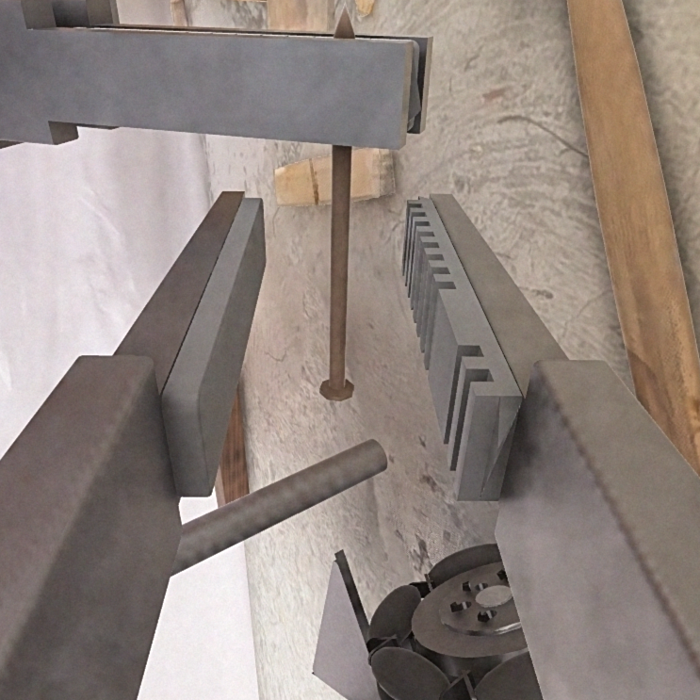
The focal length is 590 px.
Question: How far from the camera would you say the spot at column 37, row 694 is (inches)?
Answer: Somewhere near 1.1 inches.

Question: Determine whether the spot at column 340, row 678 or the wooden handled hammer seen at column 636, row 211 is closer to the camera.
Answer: Should be the wooden handled hammer seen at column 636, row 211.

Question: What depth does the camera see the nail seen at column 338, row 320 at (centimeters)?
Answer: Estimated at 10.1 centimeters.

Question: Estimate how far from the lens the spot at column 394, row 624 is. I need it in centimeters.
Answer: Looks like 38.2 centimeters.

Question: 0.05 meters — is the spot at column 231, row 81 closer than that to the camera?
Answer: No.

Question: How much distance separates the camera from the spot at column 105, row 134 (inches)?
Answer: Its depth is about 30.5 inches.

